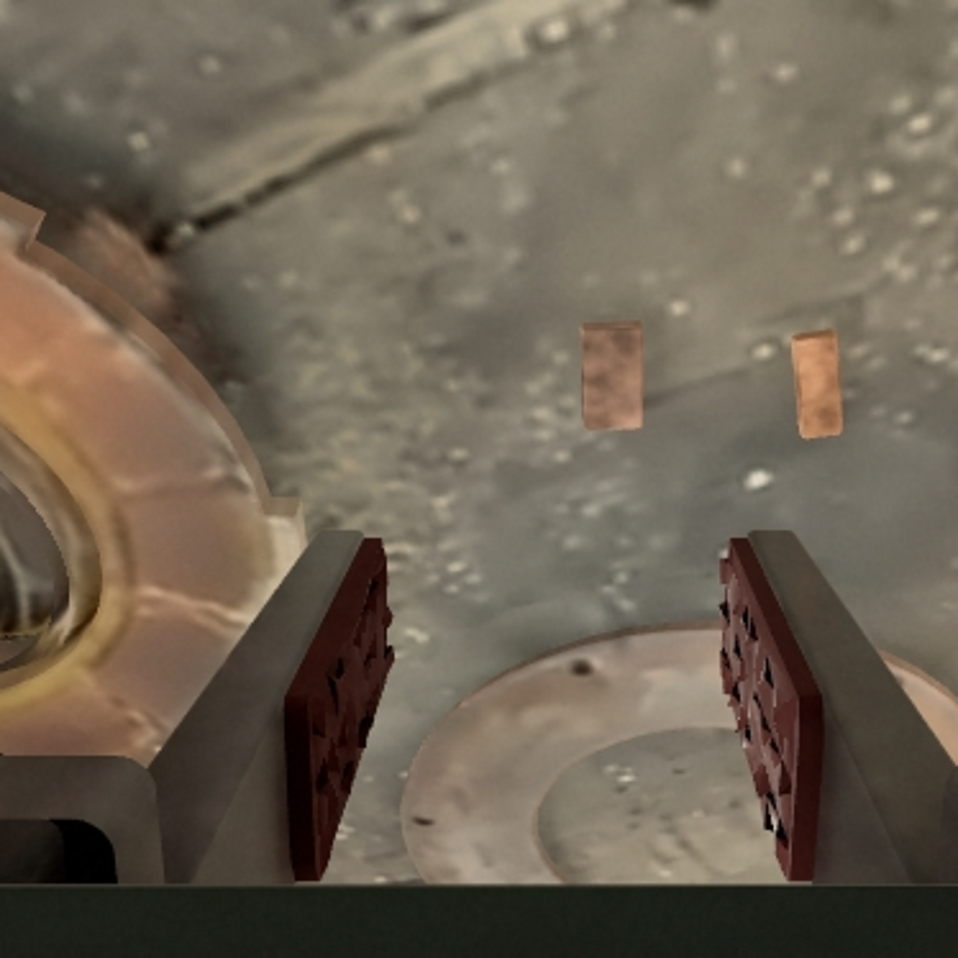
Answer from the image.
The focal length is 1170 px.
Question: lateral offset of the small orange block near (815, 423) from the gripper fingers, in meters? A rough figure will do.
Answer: Right by 0.03 meters.

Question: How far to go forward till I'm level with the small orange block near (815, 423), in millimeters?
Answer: Approx. 28 millimeters.

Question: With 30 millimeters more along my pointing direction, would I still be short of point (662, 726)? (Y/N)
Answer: Y.

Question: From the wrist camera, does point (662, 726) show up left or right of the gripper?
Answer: Right.

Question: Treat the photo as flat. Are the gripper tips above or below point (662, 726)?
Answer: Above.

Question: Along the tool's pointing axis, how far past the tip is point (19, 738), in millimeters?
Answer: Approx. 23 millimeters.

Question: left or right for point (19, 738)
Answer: Left.

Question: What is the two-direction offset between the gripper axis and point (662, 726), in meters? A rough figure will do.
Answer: Right by 0.02 meters; down by 0.04 meters.

